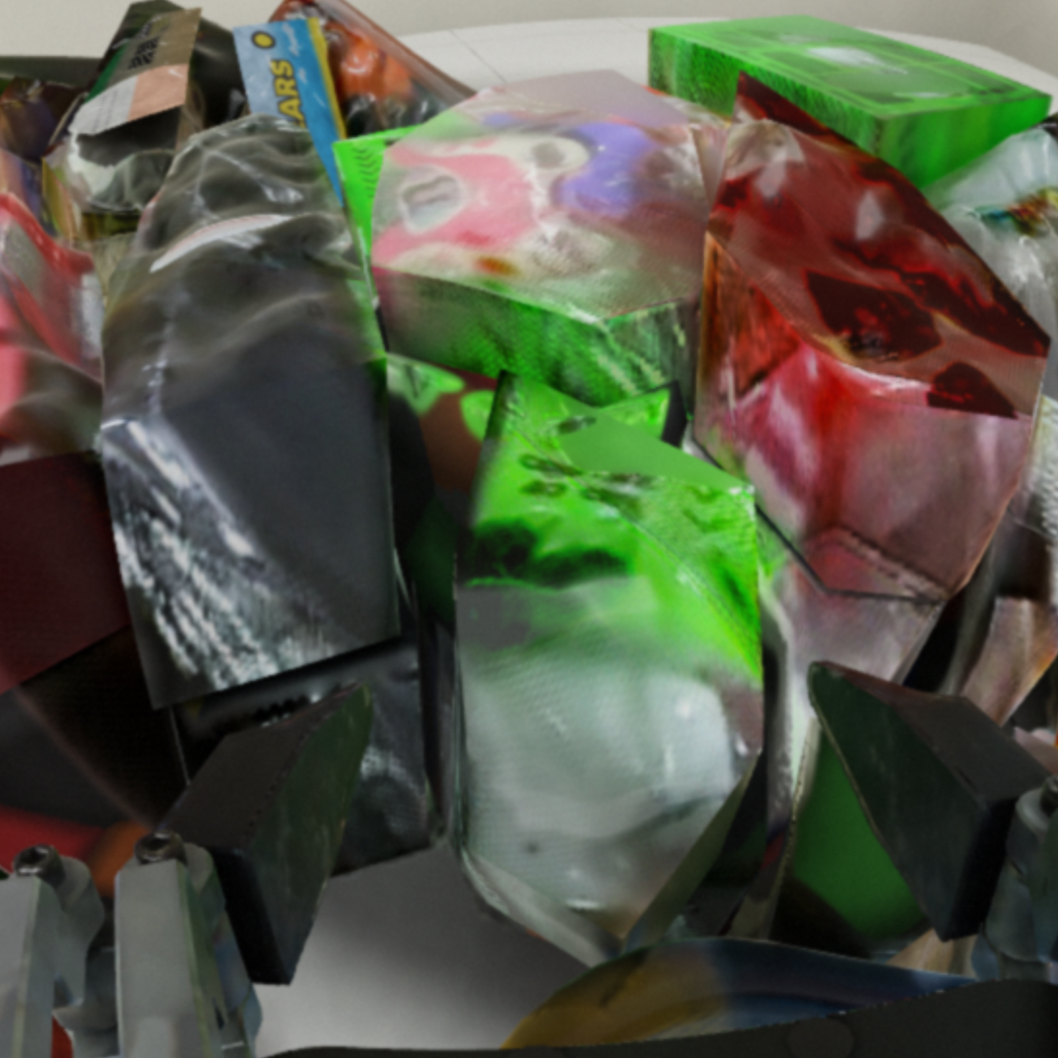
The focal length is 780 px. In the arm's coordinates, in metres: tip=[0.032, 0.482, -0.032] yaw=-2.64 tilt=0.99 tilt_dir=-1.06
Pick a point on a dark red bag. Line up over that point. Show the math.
Dark red bag: at (842, 333)
Where the gripper would land: (590, 733)
Gap right in the image ≈ 0.064 m
Gap up in the image ≈ 0.073 m
Image right, in the arm's axes = (cos(yaw), sin(yaw)) = (cos(-2.64), sin(-2.64)) = (-0.877, -0.481)
Image up, in the arm's axes = (-sin(yaw), cos(yaw)) = (0.481, -0.877)
Move = gap right × image right + gap up × image up = 0.064 × (-0.877, -0.481) + 0.073 × (0.481, -0.877) = (-0.021, -0.095) m
New position = tip + move = (0.032, 0.482) + (-0.021, -0.095) = (0.011, 0.387) m
Length of the move = √((-0.021)² + (-0.095)²) = 0.097 m
Lined up before the move (within 0.02 m)? 0.097 ≥ 0.02, so no
